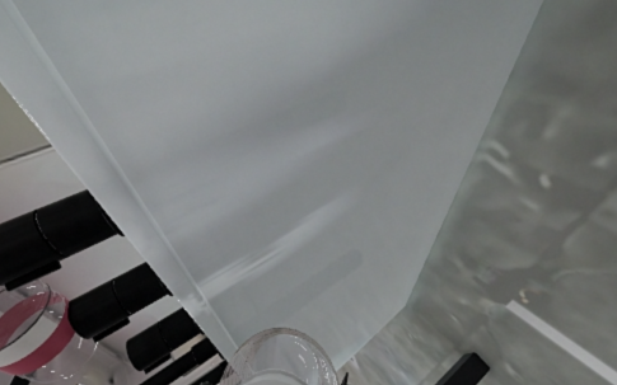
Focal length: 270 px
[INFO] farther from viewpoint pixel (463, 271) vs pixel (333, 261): pixel (463, 271)
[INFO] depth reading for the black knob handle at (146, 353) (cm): 28.4
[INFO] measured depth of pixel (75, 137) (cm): 13.3
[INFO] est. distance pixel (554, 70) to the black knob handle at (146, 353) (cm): 65.9
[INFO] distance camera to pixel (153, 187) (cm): 18.1
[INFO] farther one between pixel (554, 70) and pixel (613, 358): pixel (613, 358)
